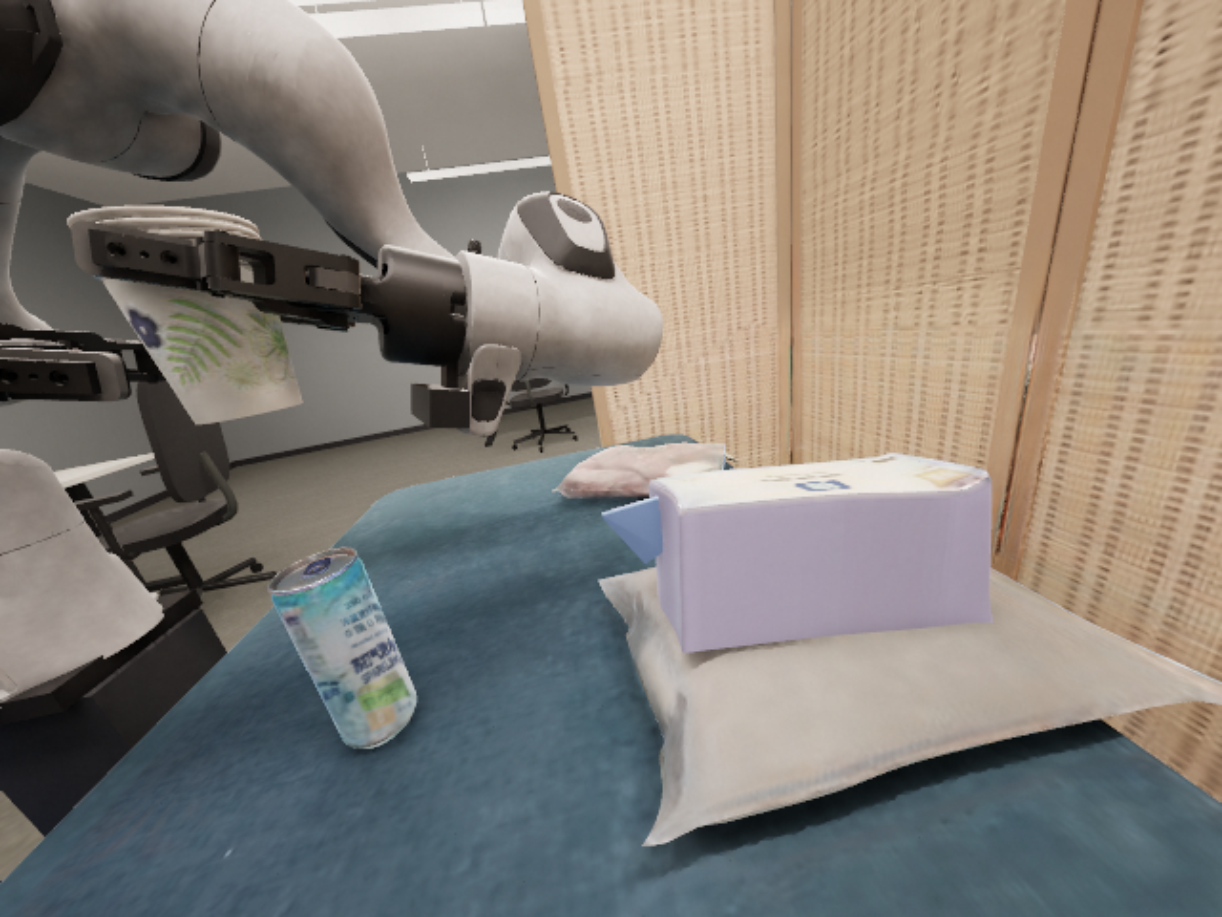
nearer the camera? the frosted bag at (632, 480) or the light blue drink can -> the light blue drink can
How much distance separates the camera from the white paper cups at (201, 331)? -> roughly 21.1 cm
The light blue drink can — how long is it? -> roughly 15.2 cm
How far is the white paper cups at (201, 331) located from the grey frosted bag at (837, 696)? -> roughly 40.2 cm
